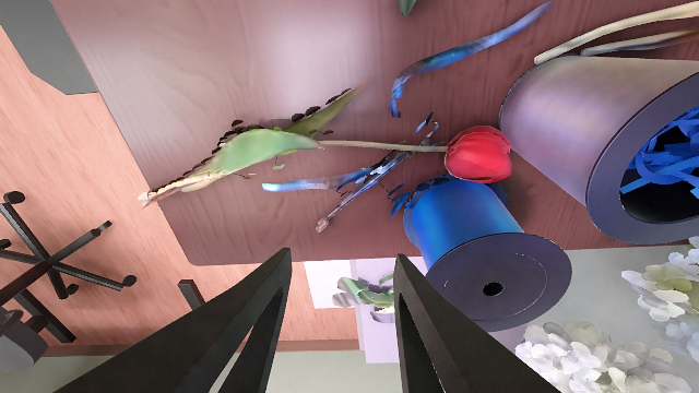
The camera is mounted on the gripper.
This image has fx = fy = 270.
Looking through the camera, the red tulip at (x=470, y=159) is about 19.0 cm away.
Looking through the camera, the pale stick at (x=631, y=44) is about 17.5 cm away.
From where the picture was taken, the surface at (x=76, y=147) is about 106.8 cm away.
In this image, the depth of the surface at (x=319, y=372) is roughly 152.7 cm.
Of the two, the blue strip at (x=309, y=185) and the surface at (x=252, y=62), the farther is the blue strip at (x=309, y=185).
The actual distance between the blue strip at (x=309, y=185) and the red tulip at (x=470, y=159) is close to 13.3 cm.
